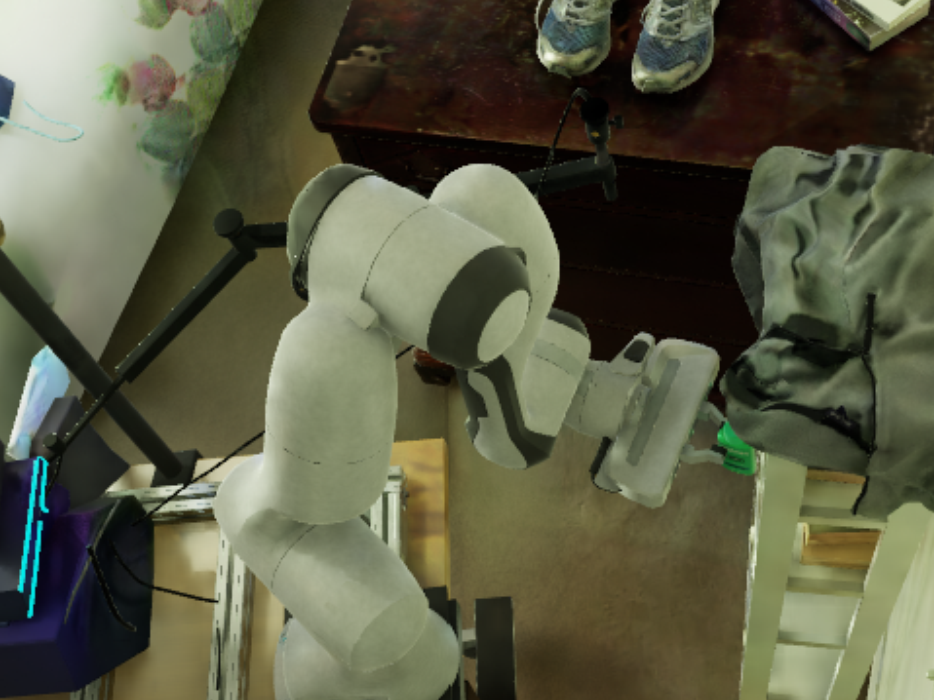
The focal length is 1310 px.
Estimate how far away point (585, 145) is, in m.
1.856
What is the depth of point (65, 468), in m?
1.577
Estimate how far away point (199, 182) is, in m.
2.965
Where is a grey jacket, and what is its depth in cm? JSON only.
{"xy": [872, 342], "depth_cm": 134.2}
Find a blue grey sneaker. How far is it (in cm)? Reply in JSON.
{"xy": [660, 57], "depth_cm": 183.0}
